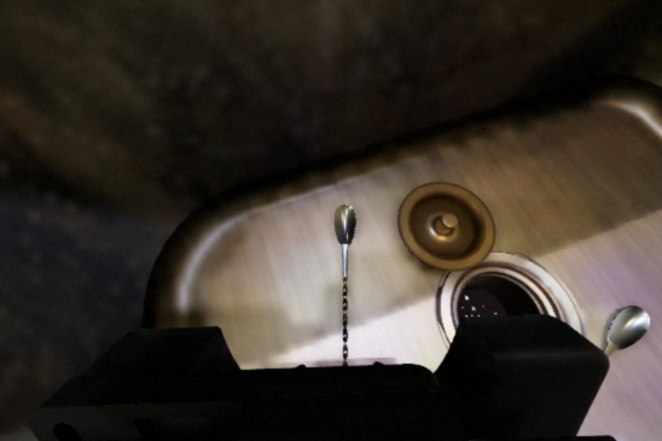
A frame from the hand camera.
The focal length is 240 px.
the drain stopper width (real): 8.2 centimeters.
